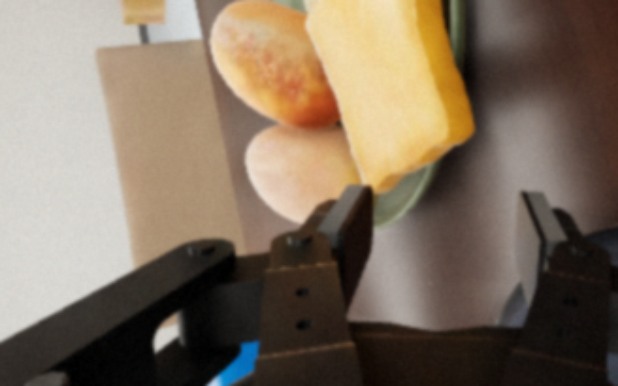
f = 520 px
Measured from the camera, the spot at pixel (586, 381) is 5.7 cm away.
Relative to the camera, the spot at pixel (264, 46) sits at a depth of 32.6 cm.
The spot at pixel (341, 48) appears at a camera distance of 27.6 cm.
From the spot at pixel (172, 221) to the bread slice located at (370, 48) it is 88.2 cm.
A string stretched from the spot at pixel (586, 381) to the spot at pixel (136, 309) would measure 7.1 cm.
